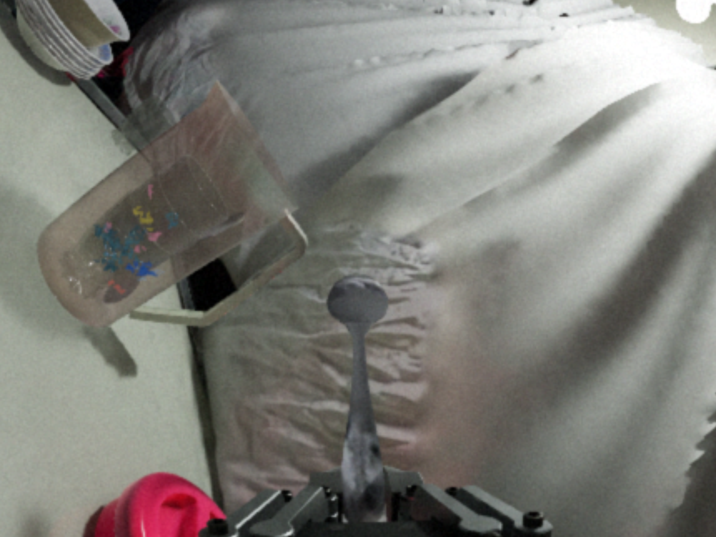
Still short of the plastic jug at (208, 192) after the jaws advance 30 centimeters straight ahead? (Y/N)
N
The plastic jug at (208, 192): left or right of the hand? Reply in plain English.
With the gripper as reference, the plastic jug at (208, 192) sits to the left.
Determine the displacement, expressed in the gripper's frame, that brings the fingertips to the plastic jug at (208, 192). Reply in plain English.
Measured from the fingertips in the tool frame, the plastic jug at (208, 192) lies 11.7 centimeters to the left, 17.2 centimeters up and 15.6 centimeters forward.
